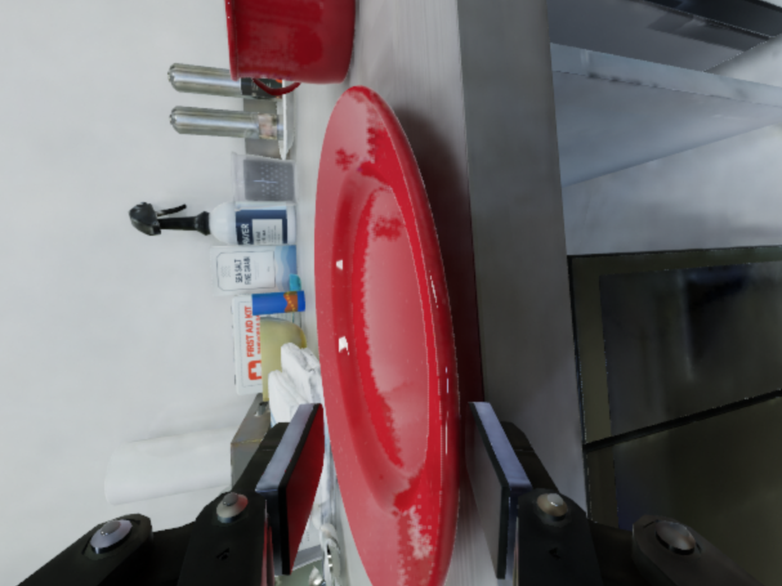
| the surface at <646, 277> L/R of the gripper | right |
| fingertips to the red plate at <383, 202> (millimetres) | 126 |
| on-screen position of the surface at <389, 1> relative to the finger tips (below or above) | above |
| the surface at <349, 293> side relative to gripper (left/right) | left |
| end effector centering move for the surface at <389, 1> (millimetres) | 4 to the left; 175 up |
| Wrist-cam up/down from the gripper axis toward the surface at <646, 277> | up |
